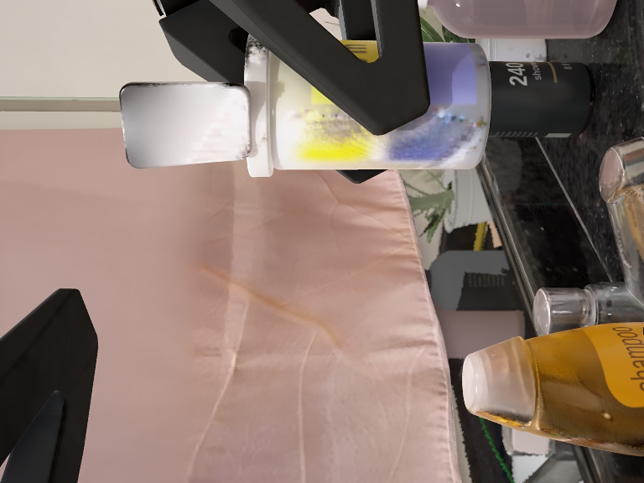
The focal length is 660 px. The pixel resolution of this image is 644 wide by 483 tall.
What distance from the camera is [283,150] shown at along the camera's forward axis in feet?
0.52

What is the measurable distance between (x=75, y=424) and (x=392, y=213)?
1.538 feet

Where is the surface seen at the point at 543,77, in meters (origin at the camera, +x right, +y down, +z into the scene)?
(0.171, -0.126, 0.504)

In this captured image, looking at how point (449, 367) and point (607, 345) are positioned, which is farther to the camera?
point (449, 367)

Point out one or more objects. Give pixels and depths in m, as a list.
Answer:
- small white container (214, 126): 0.150 m

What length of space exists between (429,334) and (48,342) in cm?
37.5

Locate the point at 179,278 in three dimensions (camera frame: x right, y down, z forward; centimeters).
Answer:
(-10.6, 2.8, 49.0)

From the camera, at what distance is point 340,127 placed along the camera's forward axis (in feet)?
0.50

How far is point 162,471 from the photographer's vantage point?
14.35 inches

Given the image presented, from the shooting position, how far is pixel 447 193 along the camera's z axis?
1.970 ft

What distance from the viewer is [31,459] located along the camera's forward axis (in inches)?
3.61

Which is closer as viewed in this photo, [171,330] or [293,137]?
[293,137]

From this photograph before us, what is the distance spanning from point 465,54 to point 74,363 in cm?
11.2

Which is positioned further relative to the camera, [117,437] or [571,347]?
[117,437]

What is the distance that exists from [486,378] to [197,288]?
0.25m

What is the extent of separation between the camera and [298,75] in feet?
0.50

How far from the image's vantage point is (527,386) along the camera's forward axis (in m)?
0.29

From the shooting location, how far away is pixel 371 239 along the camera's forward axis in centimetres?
52.6
